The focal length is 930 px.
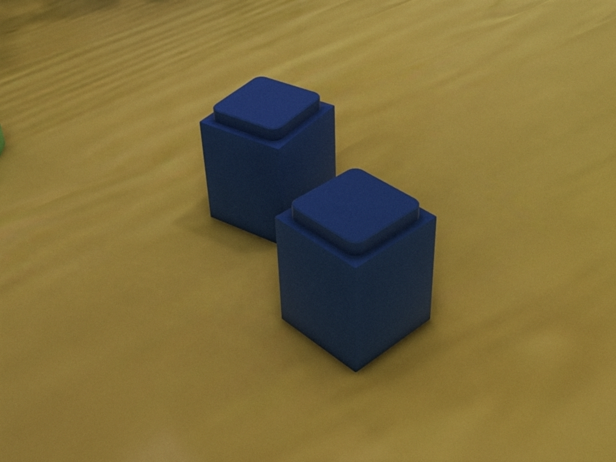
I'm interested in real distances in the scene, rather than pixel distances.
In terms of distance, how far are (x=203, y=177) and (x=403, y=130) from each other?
0.082 m

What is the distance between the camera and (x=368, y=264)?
24.5 centimetres

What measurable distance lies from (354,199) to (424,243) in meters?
0.023

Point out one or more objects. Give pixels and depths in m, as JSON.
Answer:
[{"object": "dark blue brick", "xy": [367, 240], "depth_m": 0.244}]

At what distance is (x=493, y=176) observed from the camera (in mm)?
341

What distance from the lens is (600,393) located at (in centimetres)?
25.6

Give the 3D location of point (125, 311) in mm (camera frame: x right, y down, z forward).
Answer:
(-57, 25, 289)

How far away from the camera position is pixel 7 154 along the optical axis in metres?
0.364

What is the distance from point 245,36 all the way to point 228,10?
0.103ft

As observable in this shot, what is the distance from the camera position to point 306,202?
0.257 meters

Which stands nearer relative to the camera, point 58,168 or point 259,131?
point 259,131

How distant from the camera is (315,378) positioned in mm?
264

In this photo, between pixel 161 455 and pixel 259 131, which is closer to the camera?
pixel 161 455

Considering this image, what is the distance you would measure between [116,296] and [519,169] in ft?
0.503

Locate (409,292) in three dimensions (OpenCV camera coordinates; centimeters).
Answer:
(2.9, 1.7, 26.6)

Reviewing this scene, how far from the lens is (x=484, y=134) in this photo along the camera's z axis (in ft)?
1.195

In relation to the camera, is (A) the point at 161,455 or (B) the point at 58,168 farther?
(B) the point at 58,168

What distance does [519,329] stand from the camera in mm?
277
